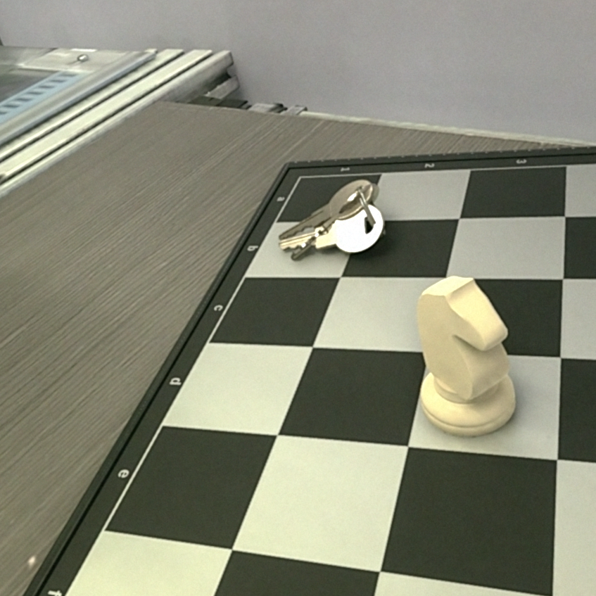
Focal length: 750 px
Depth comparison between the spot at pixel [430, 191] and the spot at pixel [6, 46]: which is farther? The spot at pixel [6, 46].
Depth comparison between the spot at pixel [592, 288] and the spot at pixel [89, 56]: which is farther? The spot at pixel [89, 56].
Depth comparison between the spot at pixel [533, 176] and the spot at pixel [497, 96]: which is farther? The spot at pixel [497, 96].
